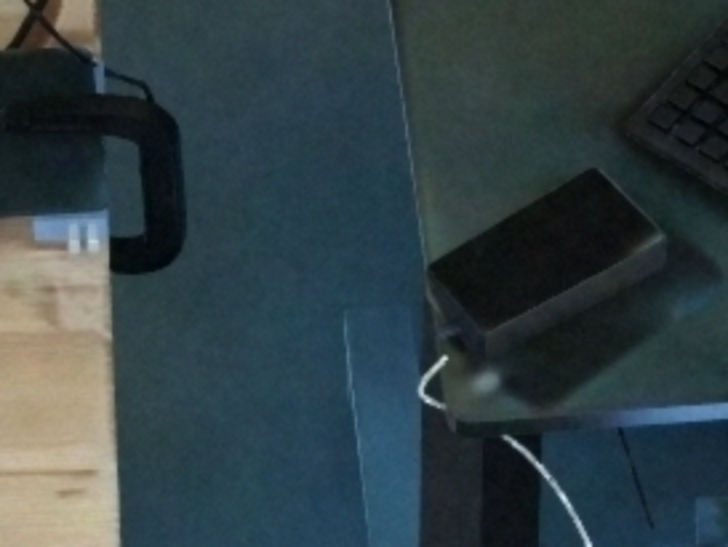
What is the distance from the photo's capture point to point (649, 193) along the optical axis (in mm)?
4542

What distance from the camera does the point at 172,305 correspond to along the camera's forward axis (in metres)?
5.682

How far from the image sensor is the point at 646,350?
4472mm

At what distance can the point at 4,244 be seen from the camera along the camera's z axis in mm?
4701

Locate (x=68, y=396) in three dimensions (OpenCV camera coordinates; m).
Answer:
(-0.182, 0.075, 4.632)

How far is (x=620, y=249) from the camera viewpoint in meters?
4.479

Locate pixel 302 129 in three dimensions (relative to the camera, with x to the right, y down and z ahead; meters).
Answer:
(-0.047, -0.111, 5.781)

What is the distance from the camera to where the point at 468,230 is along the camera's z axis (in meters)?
4.525

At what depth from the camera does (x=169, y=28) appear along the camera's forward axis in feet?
19.161

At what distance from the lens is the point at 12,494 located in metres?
4.588

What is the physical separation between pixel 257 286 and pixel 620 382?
1.257 meters

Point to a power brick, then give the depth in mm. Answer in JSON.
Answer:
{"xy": [558, 236], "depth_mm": 4485}
